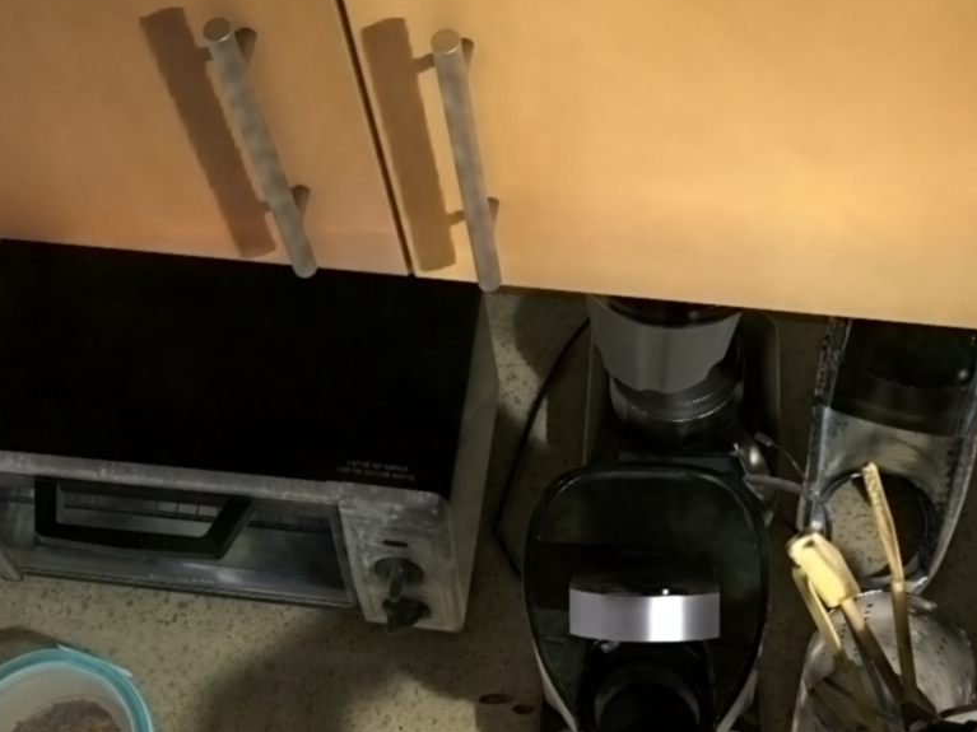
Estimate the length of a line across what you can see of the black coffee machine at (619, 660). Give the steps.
Physical size ≈ 13.9 cm
Endpoints: (537, 660), (760, 660)
Apparent size = 760 - 537 = 223 px
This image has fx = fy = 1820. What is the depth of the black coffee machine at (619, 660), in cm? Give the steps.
Depth = focal length × physical size / apparent size = 1820 × 13.9 / 223 = 113.4 cm
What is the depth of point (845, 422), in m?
1.374
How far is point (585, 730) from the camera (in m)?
1.169
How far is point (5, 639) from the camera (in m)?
1.535
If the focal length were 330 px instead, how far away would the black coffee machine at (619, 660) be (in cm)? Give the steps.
Depth = focal length × physical size / apparent size = 330 × 13.9 / 223 = 20.6 cm
